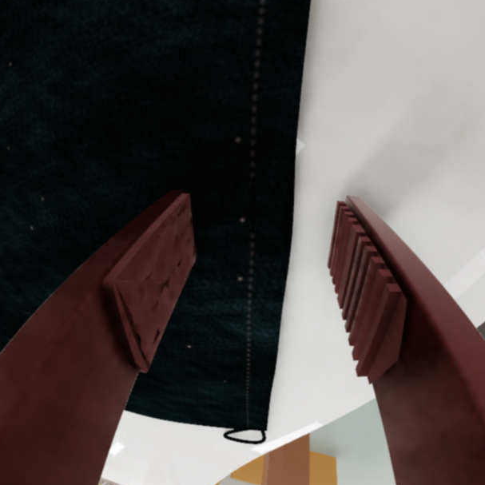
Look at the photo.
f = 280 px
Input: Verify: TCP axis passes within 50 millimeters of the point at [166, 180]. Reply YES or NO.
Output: YES
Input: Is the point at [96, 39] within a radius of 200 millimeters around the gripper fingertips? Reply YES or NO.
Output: YES
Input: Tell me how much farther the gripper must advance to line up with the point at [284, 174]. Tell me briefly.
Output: Around 6 millimeters forward.
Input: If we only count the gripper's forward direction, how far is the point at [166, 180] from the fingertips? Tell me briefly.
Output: 6 millimeters forward.
